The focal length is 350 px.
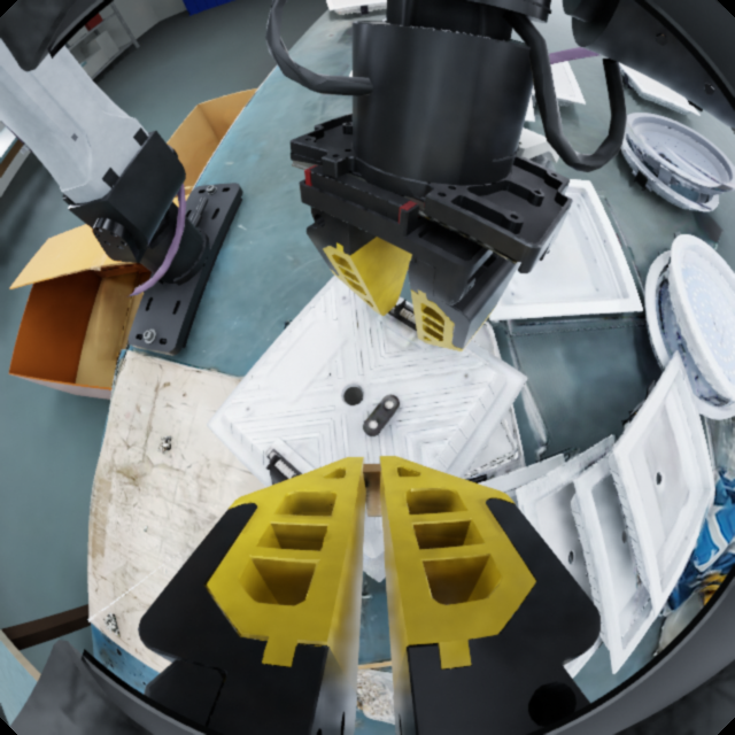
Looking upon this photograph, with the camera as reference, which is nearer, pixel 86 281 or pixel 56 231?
pixel 86 281

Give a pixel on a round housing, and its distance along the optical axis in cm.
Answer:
(670, 144), 27.0 cm

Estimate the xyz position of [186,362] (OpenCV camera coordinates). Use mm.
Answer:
(-172, -5, 302)

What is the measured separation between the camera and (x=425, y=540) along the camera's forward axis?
0.199 feet

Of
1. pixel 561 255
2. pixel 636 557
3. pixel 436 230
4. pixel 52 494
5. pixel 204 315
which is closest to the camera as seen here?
pixel 436 230

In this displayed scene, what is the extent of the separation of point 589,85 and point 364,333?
0.604 meters

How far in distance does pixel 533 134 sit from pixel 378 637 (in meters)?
0.341

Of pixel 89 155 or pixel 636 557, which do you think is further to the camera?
pixel 636 557

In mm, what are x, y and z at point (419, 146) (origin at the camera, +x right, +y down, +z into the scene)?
(14, -61, 82)

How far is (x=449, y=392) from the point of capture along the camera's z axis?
0.178 metres

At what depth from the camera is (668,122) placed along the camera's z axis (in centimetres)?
26.7

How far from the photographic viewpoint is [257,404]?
0.624 ft

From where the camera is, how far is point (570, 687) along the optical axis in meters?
0.023

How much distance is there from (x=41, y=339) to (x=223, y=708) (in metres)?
1.183

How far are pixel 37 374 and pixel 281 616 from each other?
3.830 ft

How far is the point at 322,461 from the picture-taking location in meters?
0.173

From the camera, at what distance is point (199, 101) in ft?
3.973

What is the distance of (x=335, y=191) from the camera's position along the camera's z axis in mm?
108
